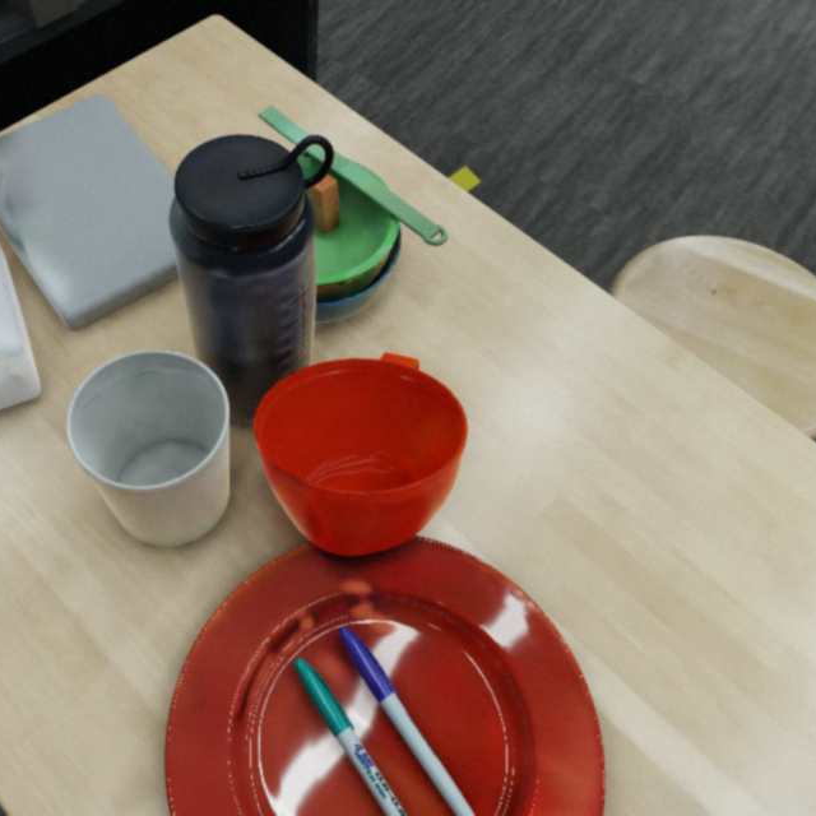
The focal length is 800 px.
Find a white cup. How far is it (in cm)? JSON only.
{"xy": [147, 437], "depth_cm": 59.2}
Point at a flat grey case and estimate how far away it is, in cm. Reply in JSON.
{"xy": [72, 218], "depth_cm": 68.6}
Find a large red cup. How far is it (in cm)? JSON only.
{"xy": [361, 443], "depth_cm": 60.3}
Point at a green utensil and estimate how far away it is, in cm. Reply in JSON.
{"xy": [371, 189], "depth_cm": 65.1}
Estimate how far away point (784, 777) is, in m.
0.507
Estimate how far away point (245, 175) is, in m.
0.455
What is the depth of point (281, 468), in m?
0.485
